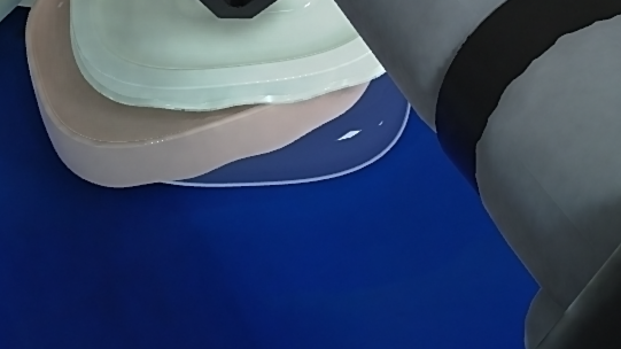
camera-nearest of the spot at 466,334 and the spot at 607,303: spot at 607,303
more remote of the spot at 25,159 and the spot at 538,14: spot at 25,159
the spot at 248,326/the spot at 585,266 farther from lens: spot at 248,326
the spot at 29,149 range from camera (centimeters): 99
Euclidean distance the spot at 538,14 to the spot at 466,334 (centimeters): 40
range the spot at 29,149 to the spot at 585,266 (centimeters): 48
